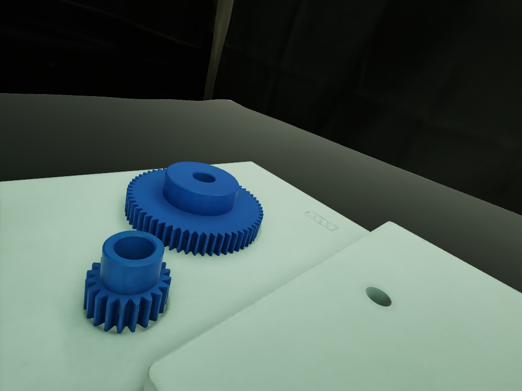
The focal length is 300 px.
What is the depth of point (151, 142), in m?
0.236
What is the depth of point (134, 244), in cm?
8.8
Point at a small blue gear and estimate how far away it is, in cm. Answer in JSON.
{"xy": [140, 270], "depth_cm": 7.8}
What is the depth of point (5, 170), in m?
0.147
